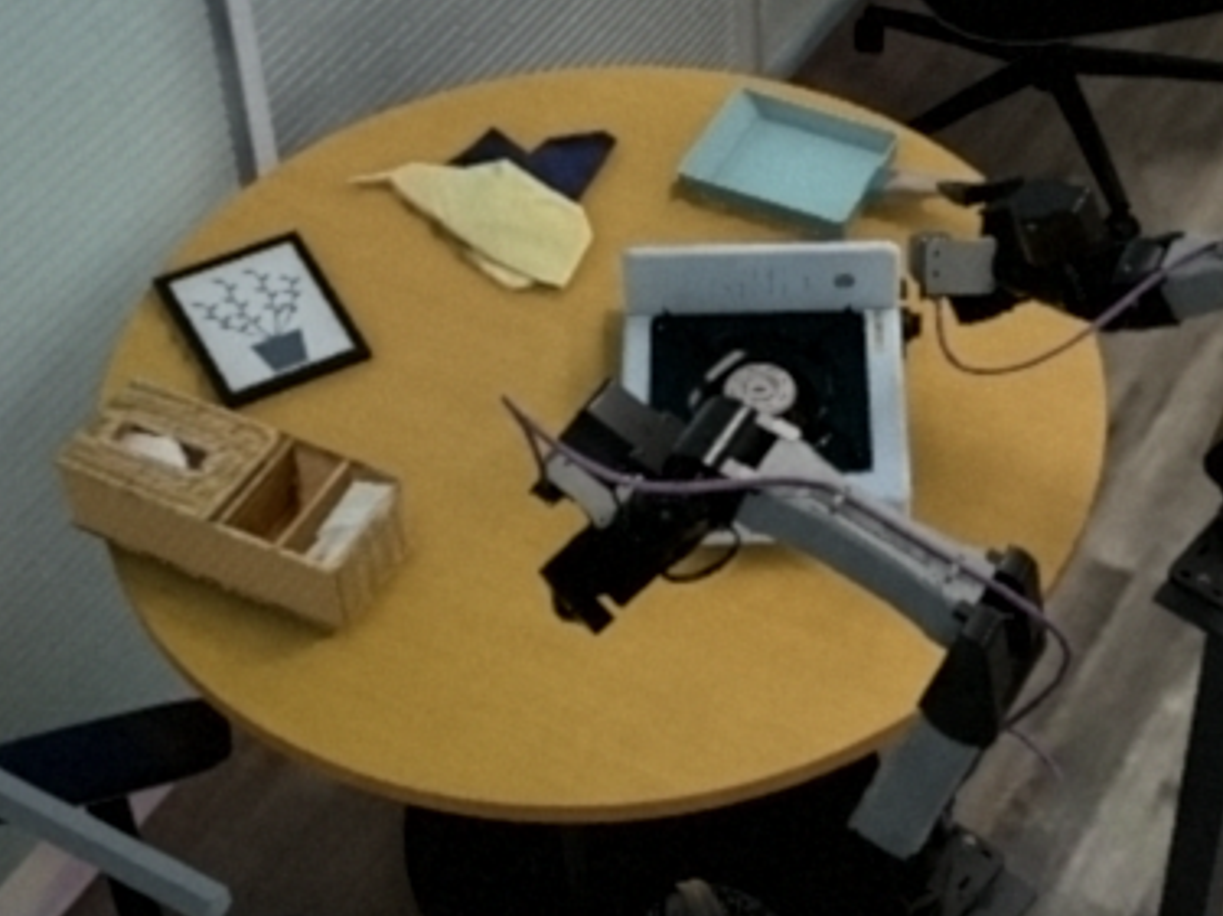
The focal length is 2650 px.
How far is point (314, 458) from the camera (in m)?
2.495
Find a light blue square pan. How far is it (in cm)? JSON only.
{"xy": [758, 132], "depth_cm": 296.2}
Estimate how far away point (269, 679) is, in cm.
239.9
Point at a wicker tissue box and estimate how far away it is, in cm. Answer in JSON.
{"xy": [174, 532], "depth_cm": 245.2}
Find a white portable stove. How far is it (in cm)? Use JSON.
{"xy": [647, 275], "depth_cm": 259.5}
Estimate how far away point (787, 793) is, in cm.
317.6
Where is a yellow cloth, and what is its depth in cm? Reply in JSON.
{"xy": [507, 229], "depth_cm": 281.4}
